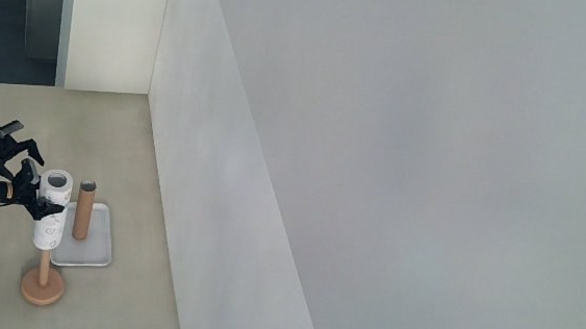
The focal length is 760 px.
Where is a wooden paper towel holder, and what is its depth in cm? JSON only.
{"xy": [50, 284], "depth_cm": 232.9}
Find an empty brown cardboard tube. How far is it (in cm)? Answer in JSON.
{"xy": [88, 198], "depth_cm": 236.3}
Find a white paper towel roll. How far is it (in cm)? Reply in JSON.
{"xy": [57, 187], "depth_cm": 200.6}
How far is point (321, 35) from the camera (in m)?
1.403
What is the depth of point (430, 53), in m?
1.038
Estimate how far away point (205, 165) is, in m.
2.147
